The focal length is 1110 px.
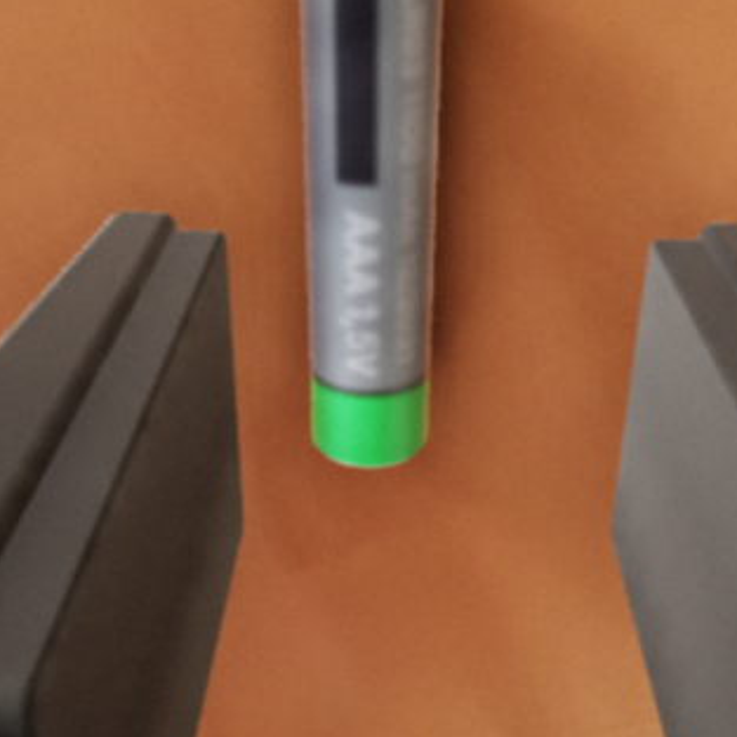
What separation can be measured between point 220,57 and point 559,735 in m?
0.08

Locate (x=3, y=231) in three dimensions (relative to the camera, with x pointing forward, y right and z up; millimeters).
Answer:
(98, -31, 12)

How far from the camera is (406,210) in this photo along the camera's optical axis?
8.6 cm

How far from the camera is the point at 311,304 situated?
0.09 m

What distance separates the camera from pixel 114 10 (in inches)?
3.50

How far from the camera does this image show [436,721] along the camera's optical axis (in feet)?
0.40

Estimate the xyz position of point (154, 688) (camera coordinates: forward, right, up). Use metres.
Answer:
(0.050, -0.010, -0.015)

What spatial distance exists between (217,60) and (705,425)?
5.4 cm

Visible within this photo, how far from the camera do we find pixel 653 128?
9.2 centimetres

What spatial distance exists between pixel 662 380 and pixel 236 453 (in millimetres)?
28

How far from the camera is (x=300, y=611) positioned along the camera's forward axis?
0.381ft

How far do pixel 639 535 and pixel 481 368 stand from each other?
0.119ft

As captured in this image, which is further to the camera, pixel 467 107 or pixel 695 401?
pixel 467 107

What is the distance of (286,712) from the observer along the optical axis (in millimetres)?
123

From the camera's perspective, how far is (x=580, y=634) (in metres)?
0.12

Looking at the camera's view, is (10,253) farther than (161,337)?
Yes
